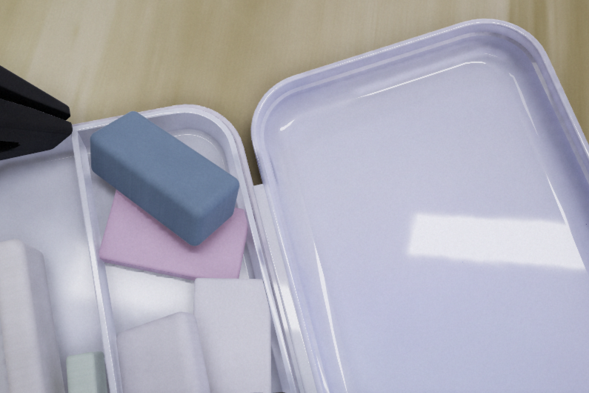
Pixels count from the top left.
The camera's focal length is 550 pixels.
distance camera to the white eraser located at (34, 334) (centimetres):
14.2
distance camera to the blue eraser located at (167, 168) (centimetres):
15.5
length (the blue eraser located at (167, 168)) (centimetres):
4.6
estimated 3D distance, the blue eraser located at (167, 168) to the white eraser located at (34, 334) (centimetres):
5.5
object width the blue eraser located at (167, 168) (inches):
0.9
